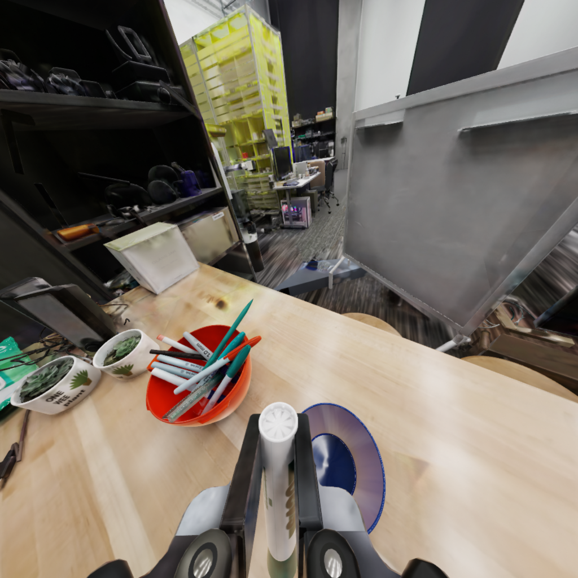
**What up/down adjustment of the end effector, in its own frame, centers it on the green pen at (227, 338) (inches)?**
You'd move 1.0 in down.

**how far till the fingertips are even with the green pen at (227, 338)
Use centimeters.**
Still 18.0 cm.

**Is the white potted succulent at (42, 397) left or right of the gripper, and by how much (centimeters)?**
38.0 cm left, more or less.

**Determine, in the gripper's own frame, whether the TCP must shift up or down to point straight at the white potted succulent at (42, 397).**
Move the gripper down.

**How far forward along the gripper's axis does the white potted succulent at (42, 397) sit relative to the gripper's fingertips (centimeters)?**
The white potted succulent at (42, 397): 16.9 cm.

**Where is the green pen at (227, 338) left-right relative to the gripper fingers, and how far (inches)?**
3.6 in left, approximately.

